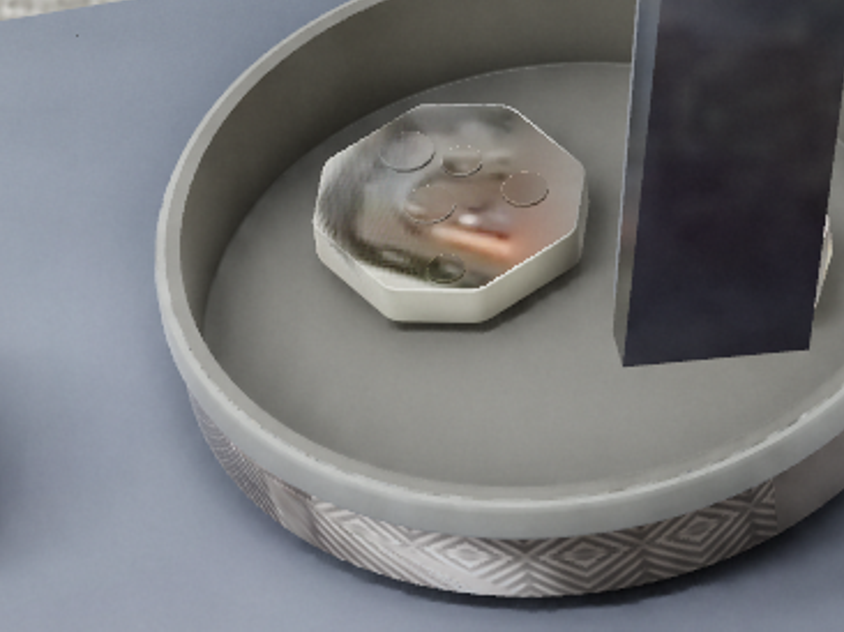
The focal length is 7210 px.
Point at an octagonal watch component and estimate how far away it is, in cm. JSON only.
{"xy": [439, 236], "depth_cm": 62.9}
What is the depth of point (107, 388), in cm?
62.9
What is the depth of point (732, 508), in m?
0.602
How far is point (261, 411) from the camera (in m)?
0.605
